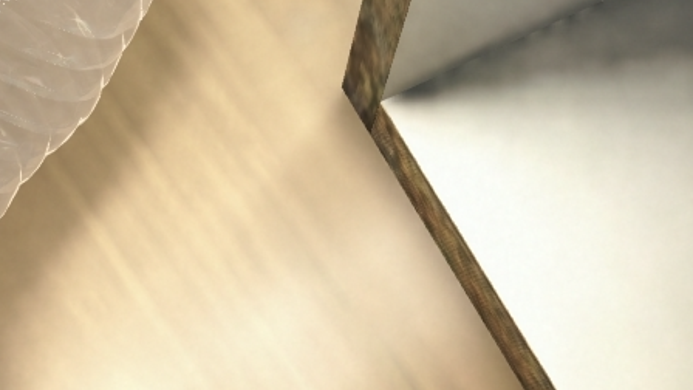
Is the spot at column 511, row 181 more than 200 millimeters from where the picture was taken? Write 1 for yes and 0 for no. 1
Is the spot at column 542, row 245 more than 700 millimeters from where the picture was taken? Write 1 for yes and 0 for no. 0
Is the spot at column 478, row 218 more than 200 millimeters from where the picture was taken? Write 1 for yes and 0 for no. 1
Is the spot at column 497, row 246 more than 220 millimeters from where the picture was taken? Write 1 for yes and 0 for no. 1
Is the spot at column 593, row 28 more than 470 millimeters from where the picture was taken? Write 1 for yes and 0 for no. 0
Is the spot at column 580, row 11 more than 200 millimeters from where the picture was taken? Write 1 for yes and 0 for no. 1
